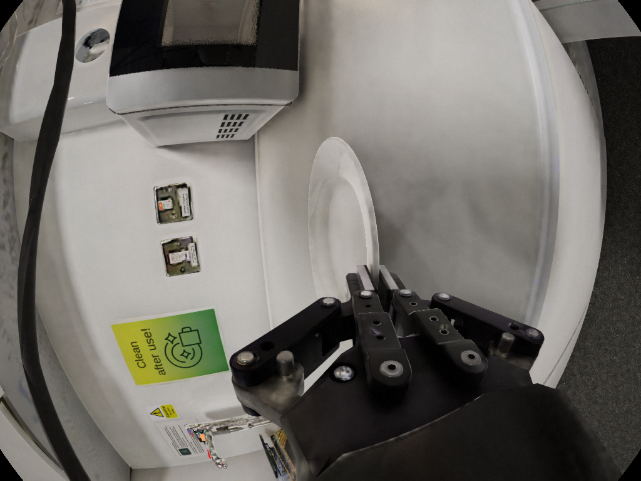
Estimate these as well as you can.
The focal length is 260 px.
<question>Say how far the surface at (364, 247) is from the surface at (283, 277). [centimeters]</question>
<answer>32.6 centimeters</answer>
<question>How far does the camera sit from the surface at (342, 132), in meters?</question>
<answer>0.245 meters</answer>
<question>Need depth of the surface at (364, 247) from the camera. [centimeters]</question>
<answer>19.7 centimeters</answer>
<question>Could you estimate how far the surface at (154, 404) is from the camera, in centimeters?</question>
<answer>55.5 centimeters</answer>
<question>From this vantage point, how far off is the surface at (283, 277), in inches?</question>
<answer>19.7 inches</answer>
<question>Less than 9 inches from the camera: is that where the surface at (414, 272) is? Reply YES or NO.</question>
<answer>YES</answer>
